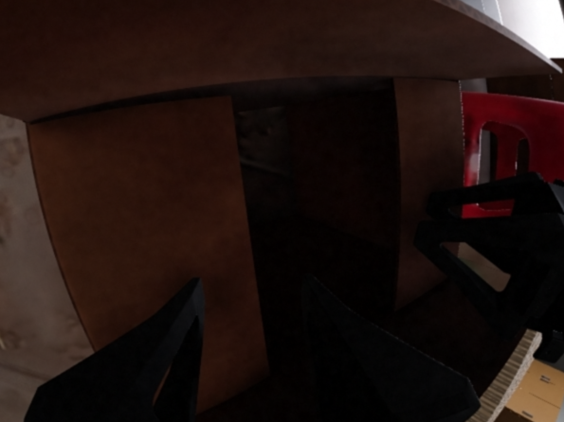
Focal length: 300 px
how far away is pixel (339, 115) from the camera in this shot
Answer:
0.308 m
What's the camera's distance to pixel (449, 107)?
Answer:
0.180 m
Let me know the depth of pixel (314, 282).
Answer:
0.102 m
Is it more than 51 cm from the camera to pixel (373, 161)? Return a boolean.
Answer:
False
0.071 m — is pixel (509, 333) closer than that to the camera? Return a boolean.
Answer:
False
